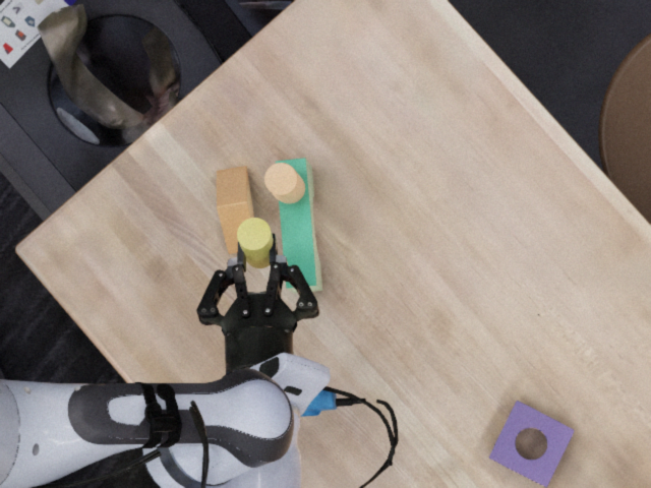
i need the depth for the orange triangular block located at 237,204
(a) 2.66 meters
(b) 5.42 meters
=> (a)
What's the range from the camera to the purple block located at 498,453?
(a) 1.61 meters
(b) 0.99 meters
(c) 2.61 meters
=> (c)
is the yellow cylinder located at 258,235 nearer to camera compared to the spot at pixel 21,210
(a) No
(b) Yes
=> (b)
